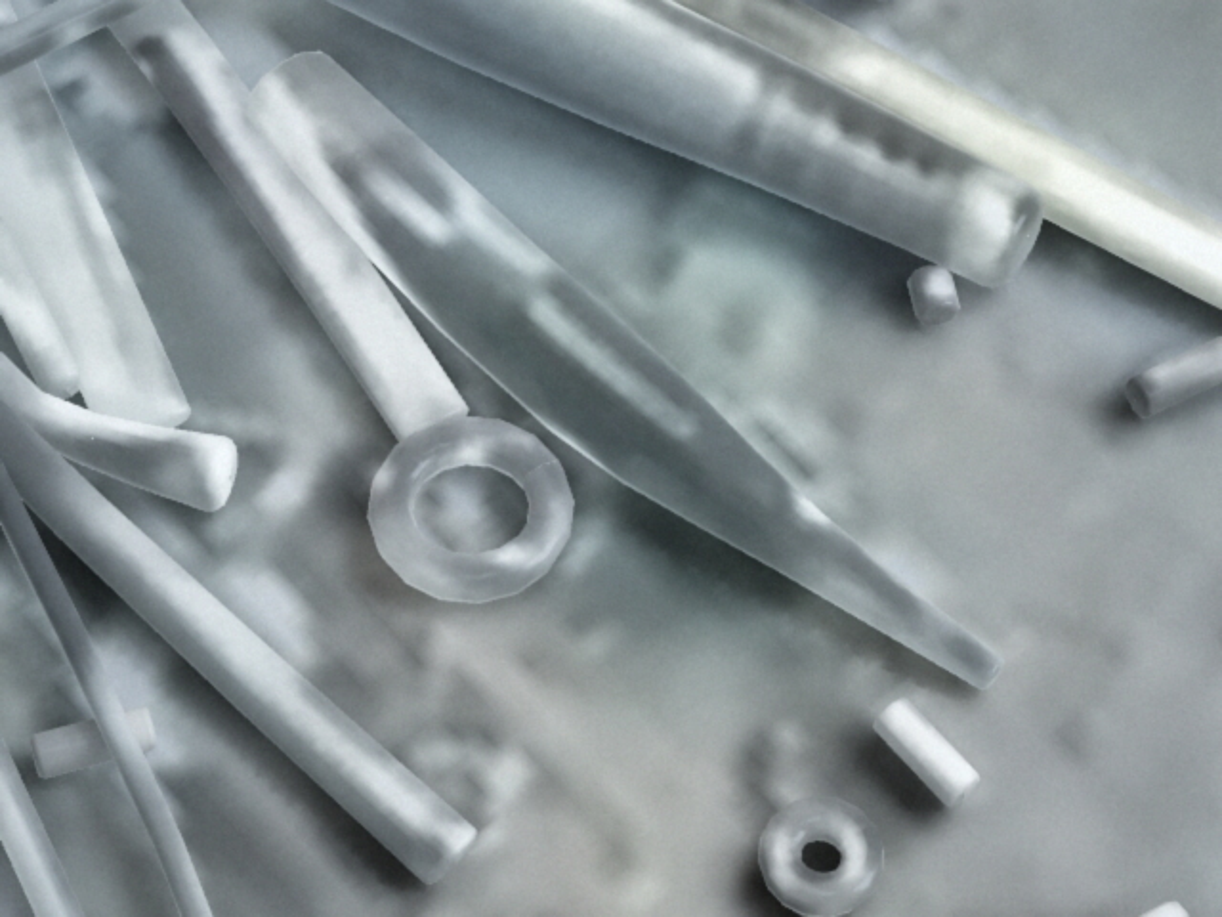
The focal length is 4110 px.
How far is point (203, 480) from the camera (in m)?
0.496
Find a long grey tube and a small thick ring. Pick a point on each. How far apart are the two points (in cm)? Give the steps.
Long grey tube: at (896, 197), depth ≈ 51.6 cm
Small thick ring: at (787, 874), depth ≈ 47.9 cm
Gap across the image ≈ 8.2 cm
Depth gap = 51.6 - 47.9 = 3.7 cm
Straight-line distance = √(gap across the image² + depth gap²) = √(8.2² + 3.7²) = 9.0 cm
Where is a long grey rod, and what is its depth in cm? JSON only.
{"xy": [310, 732], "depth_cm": 48.4}
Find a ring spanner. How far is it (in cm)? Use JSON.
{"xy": [344, 306], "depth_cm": 51.2}
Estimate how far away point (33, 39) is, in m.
0.506
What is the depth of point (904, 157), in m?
0.517
